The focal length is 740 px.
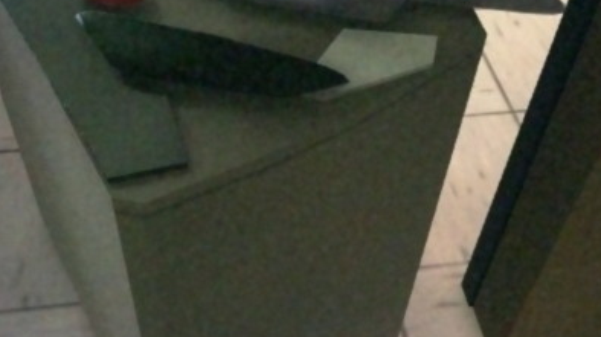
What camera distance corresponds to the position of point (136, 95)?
45.4 cm

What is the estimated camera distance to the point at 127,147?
0.42m

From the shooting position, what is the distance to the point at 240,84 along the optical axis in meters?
0.45

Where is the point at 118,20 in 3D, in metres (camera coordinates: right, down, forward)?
(-0.115, -0.093, 0.468)

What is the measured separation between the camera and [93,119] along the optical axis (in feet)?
1.44

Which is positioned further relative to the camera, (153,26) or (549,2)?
(549,2)

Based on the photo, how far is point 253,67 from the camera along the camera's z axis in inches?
17.46

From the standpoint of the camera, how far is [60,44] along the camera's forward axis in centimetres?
48.3

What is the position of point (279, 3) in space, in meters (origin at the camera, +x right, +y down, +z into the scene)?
(-0.014, -0.114, 0.513)

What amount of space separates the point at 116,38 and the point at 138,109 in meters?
0.05

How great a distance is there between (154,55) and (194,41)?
2.5 cm

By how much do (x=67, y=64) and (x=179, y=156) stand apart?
110 millimetres

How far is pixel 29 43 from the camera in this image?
0.48m

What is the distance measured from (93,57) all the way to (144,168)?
4.16 inches

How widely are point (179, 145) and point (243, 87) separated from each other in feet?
0.18

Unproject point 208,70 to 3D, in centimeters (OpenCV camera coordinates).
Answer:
(-5.5, -5.9, 44.5)

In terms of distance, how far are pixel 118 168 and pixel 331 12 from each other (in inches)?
7.49

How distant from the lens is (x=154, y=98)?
0.45 meters

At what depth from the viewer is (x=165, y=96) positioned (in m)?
0.46
